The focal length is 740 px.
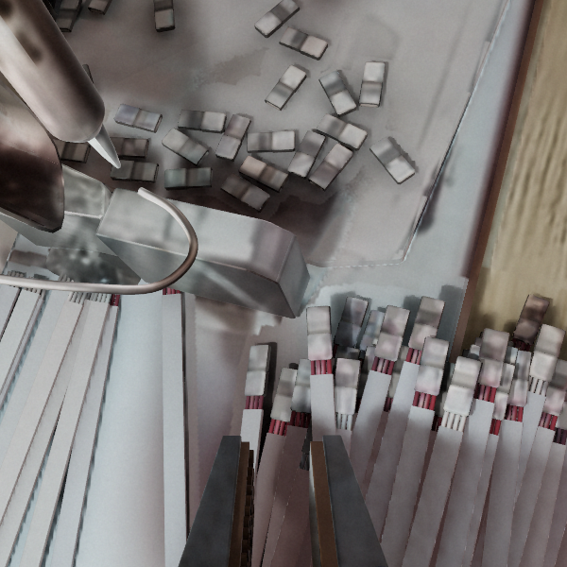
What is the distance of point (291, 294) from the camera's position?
0.209 m

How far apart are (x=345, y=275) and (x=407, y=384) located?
0.139 feet

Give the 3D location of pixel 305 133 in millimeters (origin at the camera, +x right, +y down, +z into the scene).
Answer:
(7, -48, 242)

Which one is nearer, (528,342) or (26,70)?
(26,70)

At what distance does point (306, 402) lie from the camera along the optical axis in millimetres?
210

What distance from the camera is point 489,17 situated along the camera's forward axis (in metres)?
0.246

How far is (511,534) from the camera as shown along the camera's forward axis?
19.5cm

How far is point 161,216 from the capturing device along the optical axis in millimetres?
195

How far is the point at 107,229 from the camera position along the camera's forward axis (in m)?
0.196

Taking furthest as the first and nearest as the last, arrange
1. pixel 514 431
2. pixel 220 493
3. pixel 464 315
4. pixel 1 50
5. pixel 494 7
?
pixel 494 7 → pixel 464 315 → pixel 514 431 → pixel 220 493 → pixel 1 50

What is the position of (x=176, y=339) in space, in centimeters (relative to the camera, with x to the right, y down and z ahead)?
(-3.3, 1.7, 22.7)

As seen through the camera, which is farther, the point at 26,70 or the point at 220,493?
the point at 220,493

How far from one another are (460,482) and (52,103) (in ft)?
0.447

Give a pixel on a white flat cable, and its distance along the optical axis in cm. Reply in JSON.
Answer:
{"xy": [173, 501], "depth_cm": 21.2}

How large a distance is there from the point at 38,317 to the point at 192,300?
5.1 centimetres

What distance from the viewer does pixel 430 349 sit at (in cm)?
20.3

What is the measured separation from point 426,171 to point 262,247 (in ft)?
0.232

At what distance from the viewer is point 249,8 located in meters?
0.260
